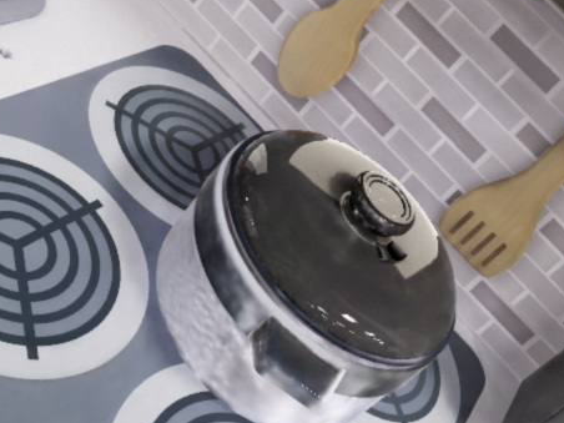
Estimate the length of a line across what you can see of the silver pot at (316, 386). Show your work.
Physical size ≈ 11.0 cm
Opposite edges: (182, 214), (360, 414)
Size in the image = √((360 − 182)² + (414 − 214)²) = 268 px
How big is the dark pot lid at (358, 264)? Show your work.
Physical size ≈ 11.9 cm
Opposite edges: (239, 145), (443, 349)
Size in the image = √((443 − 239)² + (349 − 145)²) = 288 px
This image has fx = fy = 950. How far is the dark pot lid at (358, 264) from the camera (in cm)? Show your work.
Depth = focal length × physical size ÷ size in the image = 950 × 11.9 ÷ 288 = 39.3 cm
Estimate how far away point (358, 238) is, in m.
0.385
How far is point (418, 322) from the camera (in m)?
0.377
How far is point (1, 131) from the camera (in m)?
0.414
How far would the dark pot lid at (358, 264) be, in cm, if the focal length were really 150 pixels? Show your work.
Depth = focal length × physical size ÷ size in the image = 150 × 11.9 ÷ 288 = 6.2 cm
